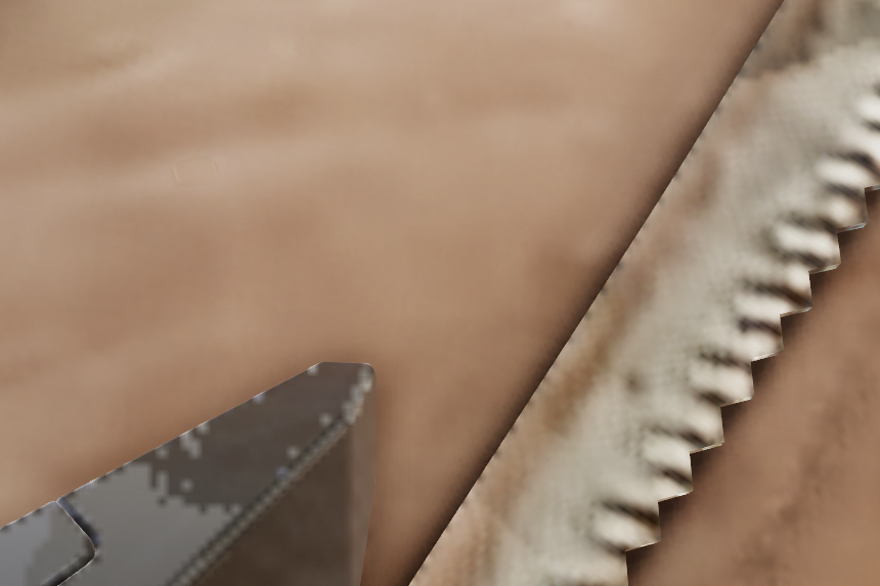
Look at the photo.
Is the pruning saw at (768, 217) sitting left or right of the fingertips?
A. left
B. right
B

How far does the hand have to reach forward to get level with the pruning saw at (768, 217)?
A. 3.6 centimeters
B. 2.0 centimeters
A

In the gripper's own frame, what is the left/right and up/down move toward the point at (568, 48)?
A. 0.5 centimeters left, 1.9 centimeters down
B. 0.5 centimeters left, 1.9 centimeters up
B

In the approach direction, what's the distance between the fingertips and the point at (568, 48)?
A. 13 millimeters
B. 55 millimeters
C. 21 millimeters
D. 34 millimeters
B

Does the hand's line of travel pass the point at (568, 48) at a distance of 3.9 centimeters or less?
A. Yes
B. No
A

